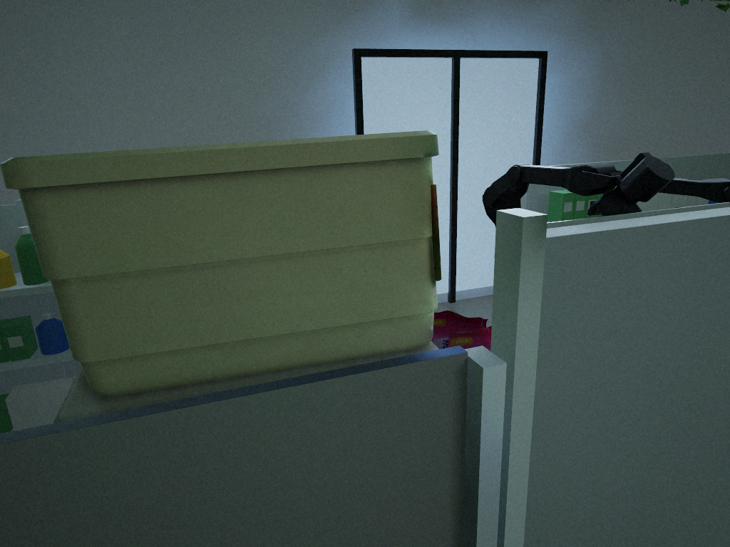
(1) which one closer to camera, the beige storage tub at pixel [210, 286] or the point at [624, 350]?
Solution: beige storage tub at pixel [210, 286]
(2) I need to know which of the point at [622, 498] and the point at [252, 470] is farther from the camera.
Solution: point at [622, 498]
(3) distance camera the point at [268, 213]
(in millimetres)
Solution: 527
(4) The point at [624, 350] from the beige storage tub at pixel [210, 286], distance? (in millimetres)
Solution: 516
